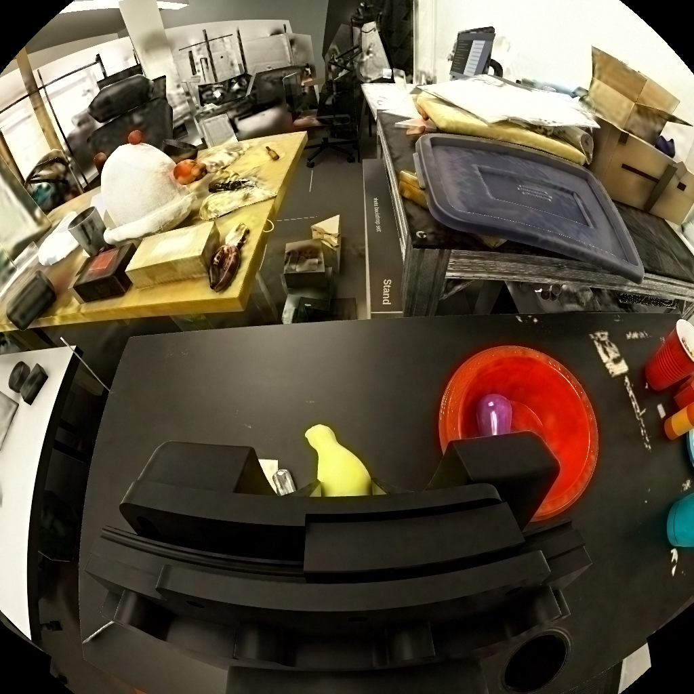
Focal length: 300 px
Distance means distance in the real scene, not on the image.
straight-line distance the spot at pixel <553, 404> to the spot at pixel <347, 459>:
0.263 metres
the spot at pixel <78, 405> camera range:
1.145 metres
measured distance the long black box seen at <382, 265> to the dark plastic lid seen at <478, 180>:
0.230 metres
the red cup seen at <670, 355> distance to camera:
0.241 metres
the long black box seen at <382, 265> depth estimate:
0.531 metres
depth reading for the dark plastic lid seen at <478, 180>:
0.353 metres
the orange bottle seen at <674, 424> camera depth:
0.230 metres
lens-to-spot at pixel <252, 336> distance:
0.379 metres
